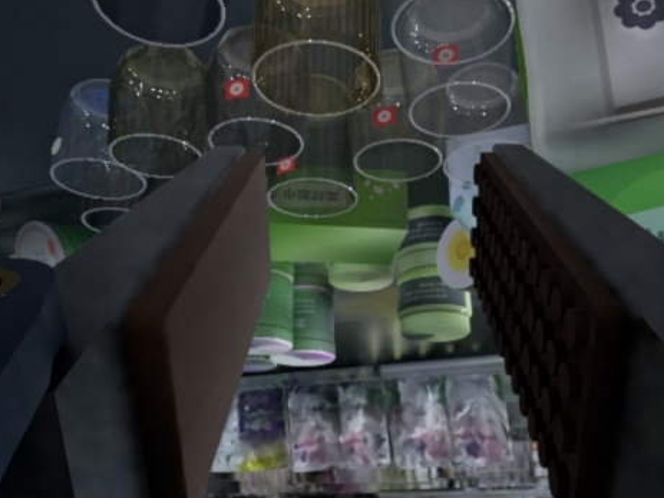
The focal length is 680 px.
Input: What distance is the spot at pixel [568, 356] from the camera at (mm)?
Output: 56 millimeters
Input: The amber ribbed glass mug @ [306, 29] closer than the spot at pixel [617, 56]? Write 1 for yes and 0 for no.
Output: 0
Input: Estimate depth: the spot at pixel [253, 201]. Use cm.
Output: 9 centimeters
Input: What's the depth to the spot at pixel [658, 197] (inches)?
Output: 11 inches
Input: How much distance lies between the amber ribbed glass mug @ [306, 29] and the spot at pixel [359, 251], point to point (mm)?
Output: 490 millimeters
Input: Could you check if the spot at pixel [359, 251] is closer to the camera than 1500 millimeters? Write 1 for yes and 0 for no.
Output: 1
